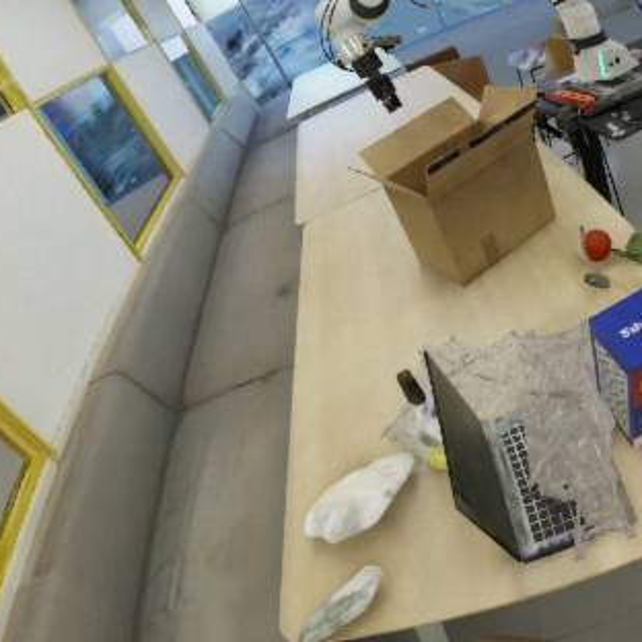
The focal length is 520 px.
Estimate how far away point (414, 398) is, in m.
0.79
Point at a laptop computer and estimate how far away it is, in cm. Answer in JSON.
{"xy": [501, 461], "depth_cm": 81.5}
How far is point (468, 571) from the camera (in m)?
0.71
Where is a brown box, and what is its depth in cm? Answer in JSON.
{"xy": [472, 190], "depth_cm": 111.9}
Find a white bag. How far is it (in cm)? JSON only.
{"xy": [365, 490], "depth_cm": 84.3}
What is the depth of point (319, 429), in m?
1.11
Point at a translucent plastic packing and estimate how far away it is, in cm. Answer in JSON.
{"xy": [575, 426], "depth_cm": 77.2}
